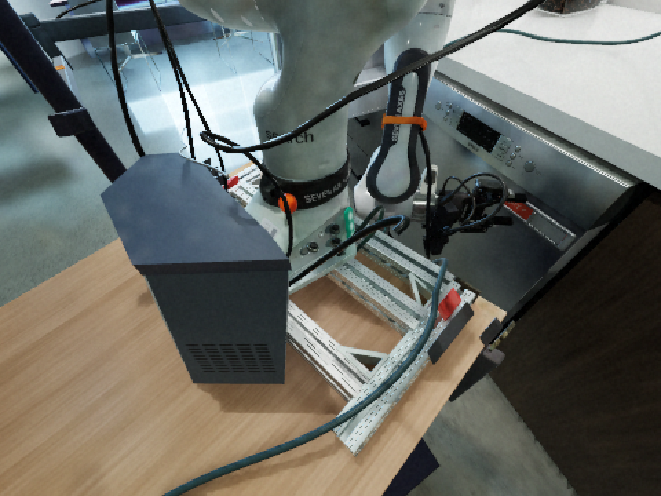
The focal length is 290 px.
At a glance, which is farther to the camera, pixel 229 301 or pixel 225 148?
pixel 229 301

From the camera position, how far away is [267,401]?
15.03 inches

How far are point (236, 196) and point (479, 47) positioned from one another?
28.47 inches

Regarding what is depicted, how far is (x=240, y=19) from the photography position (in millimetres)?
257

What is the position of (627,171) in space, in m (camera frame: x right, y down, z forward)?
(0.465, -0.121, 0.510)

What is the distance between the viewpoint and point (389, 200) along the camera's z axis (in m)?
0.58

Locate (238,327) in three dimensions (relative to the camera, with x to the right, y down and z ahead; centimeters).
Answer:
(-10.0, 8.4, 30.2)

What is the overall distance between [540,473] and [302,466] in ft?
3.17

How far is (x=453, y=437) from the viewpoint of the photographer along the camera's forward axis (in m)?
0.98

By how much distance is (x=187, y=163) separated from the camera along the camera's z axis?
32.1 centimetres

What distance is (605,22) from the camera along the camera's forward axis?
83.4cm

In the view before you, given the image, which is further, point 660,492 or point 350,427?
point 660,492

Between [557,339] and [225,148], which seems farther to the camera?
[557,339]

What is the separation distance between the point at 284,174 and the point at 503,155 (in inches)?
21.34

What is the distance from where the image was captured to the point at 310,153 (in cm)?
32.9

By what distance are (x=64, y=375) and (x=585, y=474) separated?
1193 millimetres

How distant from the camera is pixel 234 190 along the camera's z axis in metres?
0.59
